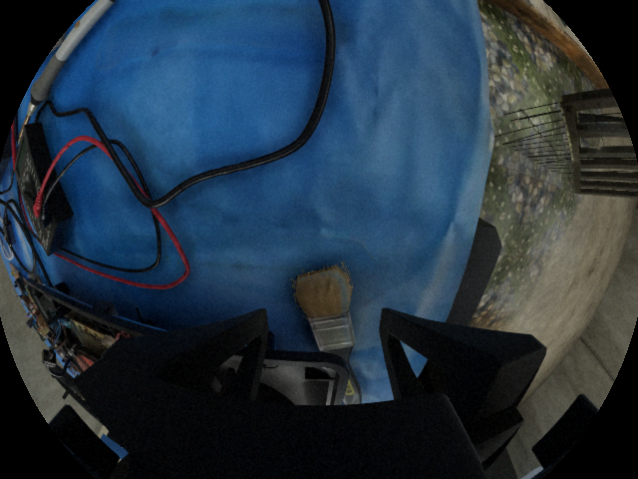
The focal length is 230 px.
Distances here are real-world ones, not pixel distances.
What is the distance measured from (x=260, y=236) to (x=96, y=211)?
0.146 meters

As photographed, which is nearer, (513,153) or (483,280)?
(483,280)

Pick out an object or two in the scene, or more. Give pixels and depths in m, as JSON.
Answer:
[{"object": "red probe cable", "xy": [81, 265], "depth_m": 0.134}, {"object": "paint brush", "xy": [326, 301], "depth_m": 0.130}, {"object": "black cord", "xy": [211, 173], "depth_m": 0.100}]

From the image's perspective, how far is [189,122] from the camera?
0.098 m

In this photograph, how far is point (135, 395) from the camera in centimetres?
2.3

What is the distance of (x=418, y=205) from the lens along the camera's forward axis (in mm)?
116

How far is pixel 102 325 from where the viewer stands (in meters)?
0.111

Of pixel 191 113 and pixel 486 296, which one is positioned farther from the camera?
pixel 486 296

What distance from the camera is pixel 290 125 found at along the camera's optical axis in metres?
0.101

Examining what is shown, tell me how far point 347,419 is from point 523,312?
182.9cm

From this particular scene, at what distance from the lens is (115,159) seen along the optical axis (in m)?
0.087

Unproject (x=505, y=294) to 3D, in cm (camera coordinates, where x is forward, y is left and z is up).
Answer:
(98.2, -109.9, -32.5)

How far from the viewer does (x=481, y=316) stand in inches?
40.92

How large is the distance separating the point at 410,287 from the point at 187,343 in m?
0.131

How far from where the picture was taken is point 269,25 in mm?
77

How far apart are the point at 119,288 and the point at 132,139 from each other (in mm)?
134

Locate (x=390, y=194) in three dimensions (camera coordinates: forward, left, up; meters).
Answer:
(0.114, -0.038, 0.024)

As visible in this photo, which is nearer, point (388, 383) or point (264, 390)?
point (264, 390)
